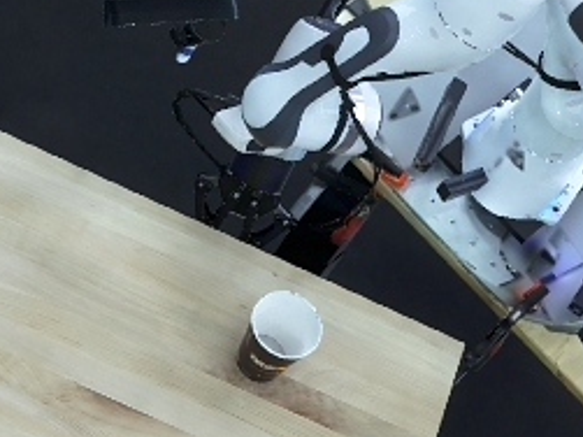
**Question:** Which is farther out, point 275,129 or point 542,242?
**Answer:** point 542,242

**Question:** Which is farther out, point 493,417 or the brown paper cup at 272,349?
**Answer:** point 493,417

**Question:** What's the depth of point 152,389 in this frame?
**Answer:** 9.5 feet

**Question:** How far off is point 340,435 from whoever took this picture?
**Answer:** 9.6 feet

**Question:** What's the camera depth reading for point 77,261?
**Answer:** 9.6 feet

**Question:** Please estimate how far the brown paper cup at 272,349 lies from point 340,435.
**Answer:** 0.4 feet

